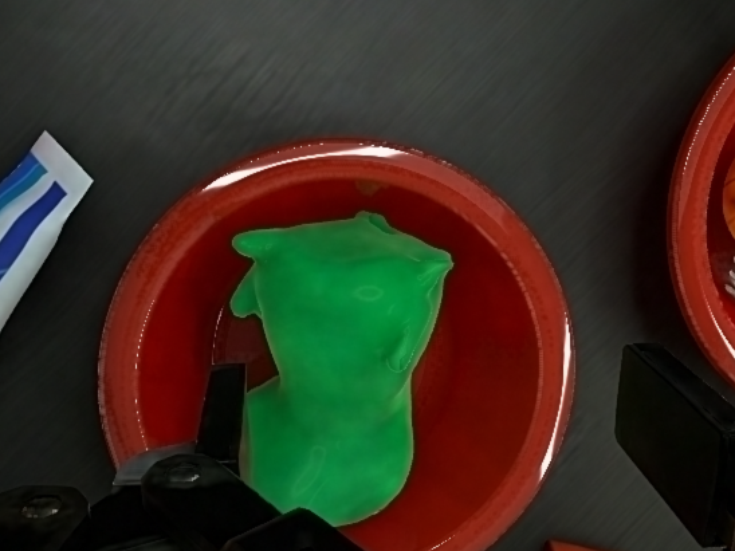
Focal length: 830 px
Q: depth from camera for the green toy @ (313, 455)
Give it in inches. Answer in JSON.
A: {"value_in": 11.4}
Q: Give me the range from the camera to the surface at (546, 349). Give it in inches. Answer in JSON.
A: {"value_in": 12.5}
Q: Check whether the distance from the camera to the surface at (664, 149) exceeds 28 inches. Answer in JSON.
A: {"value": false}
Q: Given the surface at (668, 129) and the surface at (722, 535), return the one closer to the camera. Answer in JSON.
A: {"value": "surface at (722, 535)"}
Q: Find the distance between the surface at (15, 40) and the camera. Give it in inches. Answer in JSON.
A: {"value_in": 12.5}
